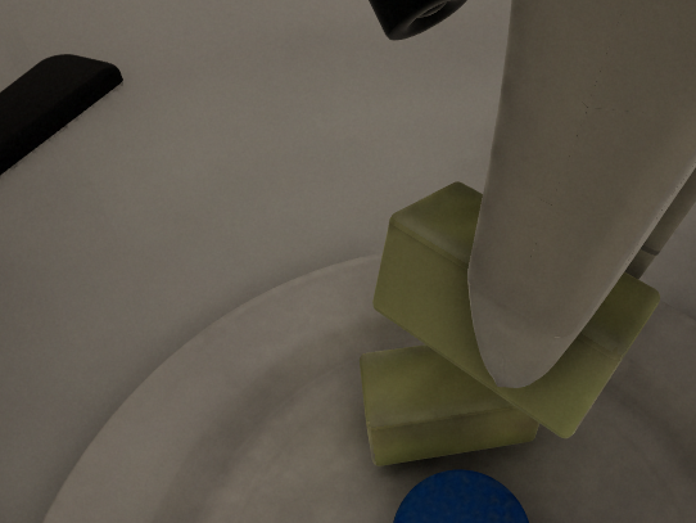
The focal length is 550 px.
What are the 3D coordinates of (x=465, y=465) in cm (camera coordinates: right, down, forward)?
(2.8, 4.9, 12.6)

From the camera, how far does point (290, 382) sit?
0.486 feet

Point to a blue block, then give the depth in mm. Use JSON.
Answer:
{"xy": [456, 521], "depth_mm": 96}

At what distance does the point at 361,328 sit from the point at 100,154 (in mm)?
145

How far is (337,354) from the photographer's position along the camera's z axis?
0.153 m

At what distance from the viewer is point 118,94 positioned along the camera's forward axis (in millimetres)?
274

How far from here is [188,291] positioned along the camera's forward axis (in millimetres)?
180

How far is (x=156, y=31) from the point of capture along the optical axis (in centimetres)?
32.2

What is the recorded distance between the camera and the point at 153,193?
0.218m

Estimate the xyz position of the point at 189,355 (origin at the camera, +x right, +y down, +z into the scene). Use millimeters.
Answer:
(-39, 24, 145)

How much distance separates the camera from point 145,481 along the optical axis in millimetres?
126

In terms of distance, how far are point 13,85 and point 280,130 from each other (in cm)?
12.0

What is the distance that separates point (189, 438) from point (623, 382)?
109mm

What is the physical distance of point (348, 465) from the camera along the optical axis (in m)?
0.130

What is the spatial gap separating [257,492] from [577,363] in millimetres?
87
